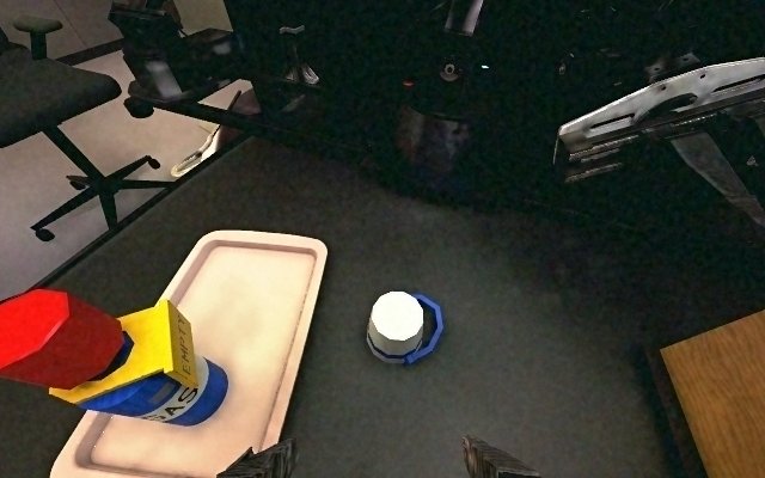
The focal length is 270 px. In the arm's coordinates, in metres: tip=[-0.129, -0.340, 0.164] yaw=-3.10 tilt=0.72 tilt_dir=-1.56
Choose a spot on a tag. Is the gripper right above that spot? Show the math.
Tag: at (171, 343)
Going straight down, the gripper lands at: (376, 449)
Offset right in the image: about -0.112 m
Offset up in the image: about 0.043 m
Image right, in the arm's axes = (cos(yaw), sin(yaw)) = (cos(-3.10), sin(-3.10)) = (-0.999, -0.042)
Image up, in the arm's axes = (-sin(yaw), cos(yaw)) = (0.042, -0.999)
Move = offset right * image right + offset up * image up = -0.112 * (-0.999, -0.042) + 0.043 * (0.042, -0.999) = (0.114, -0.038) m
Goal = tip + move = (-0.129, -0.340) + (0.114, -0.038) = (-0.015, -0.378) m
Distance to move = sqrt(0.114^2 + (-0.038)^2) = 0.120 m
Lined up (within 0.02 m)? 0.120 >= 0.02, so no
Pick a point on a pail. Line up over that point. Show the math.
Pail: at (399, 308)
Going straight down, the gripper lands at: (376, 449)
Offset right in the image: about 0.018 m
Offset up in the image: about 0.090 m
Image right, in the arm's axes = (cos(yaw), sin(yaw)) = (cos(-3.10), sin(-3.10)) = (-0.999, -0.042)
Image up, in the arm's axes = (-sin(yaw), cos(yaw)) = (0.042, -0.999)
Move = offset right * image right + offset up * image up = 0.018 * (-0.999, -0.042) + 0.090 * (0.042, -0.999) = (-0.014, -0.091) m
Goal = tip + move = (-0.129, -0.340) + (-0.014, -0.091) = (-0.143, -0.431) m
Distance to move = sqrt((-0.014)^2 + (-0.091)^2) = 0.092 m
Lined up before moving (within 0.02 m)? 0.092 >= 0.02, so no
